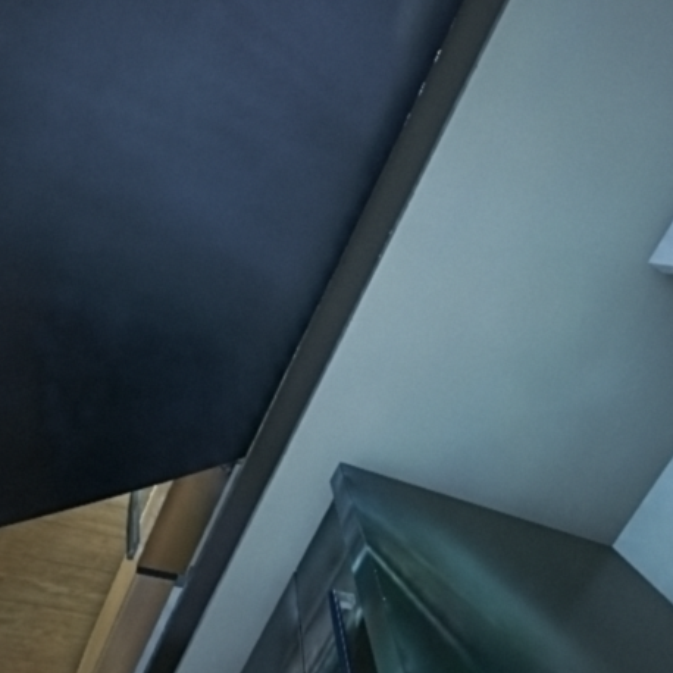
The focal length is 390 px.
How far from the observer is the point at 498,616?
0.452m

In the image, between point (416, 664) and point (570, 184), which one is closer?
point (416, 664)

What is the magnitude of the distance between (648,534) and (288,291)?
0.853m

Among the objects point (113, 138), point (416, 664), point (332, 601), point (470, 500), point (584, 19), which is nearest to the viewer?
point (113, 138)

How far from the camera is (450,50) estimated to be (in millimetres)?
502

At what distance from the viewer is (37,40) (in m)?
0.222

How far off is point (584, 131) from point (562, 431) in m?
0.490

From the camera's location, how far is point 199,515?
645mm

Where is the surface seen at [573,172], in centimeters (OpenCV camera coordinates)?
(34.7, -24.0, 55.5)

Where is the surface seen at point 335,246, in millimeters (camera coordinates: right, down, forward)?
(-1, -120, 515)

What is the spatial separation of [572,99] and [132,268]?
1.960 ft

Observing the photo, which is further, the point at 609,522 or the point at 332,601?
the point at 609,522

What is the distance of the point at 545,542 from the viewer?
2.239ft

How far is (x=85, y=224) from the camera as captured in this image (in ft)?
0.929

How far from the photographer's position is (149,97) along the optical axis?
0.273 m

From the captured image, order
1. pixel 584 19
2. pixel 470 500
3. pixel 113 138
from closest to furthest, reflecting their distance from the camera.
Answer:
pixel 113 138 → pixel 584 19 → pixel 470 500

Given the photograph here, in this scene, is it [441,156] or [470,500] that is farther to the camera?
[470,500]

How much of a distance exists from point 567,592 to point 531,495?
17.8 centimetres

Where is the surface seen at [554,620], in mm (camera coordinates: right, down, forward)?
(276, 359, 490)

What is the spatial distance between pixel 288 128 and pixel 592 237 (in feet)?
1.636

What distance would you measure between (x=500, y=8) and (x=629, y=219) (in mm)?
361

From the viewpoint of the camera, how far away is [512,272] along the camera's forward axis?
583mm

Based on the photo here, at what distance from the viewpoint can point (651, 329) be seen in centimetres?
66.3
